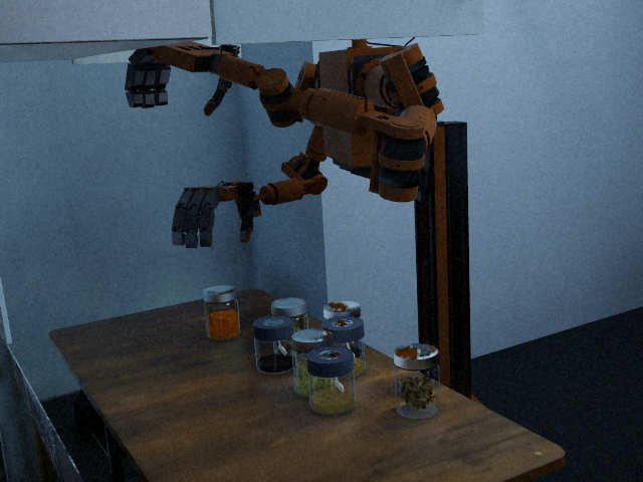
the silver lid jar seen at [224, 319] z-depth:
1.85 m
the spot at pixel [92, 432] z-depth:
3.02 m
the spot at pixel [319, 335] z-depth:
1.51 m
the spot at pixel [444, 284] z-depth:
2.19 m
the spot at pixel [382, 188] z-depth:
1.45 m
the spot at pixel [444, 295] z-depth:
2.20 m
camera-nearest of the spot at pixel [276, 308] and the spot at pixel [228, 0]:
The spot at pixel [228, 0]
